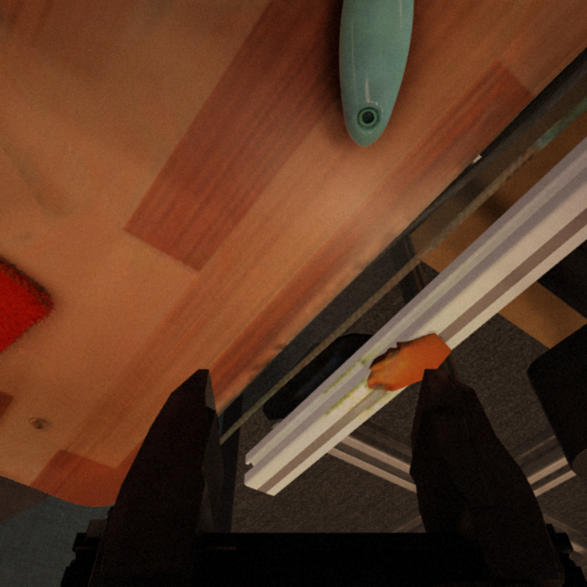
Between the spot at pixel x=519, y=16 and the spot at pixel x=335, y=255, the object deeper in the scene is the spot at pixel x=335, y=255.
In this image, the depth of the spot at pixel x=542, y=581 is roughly 91 millimetres.
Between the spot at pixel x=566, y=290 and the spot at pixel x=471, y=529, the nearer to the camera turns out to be the spot at pixel x=471, y=529.
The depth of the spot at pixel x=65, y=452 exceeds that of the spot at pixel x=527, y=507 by 161 millimetres.
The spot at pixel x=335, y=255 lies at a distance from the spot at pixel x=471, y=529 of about 111 millimetres.
